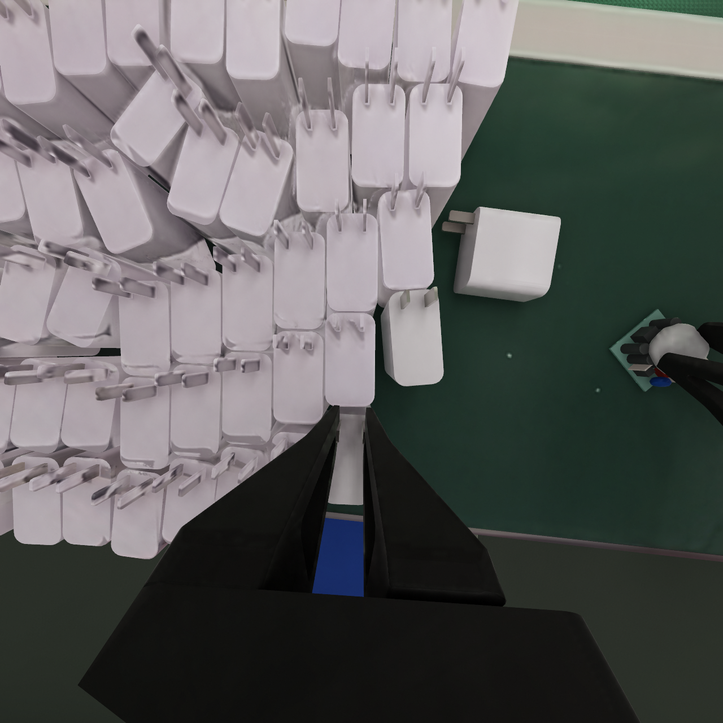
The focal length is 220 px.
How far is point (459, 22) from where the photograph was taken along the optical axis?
113mm

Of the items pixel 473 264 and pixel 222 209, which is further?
pixel 473 264

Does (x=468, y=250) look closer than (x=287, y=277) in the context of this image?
No

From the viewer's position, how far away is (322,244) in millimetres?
117

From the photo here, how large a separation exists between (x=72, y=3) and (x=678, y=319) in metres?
0.396

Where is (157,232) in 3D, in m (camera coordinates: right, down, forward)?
(-0.109, -0.069, 0.120)

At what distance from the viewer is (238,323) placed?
119 mm

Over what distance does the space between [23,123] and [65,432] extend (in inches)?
6.97

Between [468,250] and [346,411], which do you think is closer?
[346,411]

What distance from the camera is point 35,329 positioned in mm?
120

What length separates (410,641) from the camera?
0.031 metres

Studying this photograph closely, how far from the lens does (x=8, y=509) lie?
0.424ft

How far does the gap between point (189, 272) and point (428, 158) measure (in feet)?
0.430

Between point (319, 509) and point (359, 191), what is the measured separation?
15.2 centimetres

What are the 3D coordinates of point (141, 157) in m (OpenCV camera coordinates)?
(-0.113, -0.105, 0.115)

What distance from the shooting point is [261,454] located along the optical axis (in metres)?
0.123

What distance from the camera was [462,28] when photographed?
0.111m
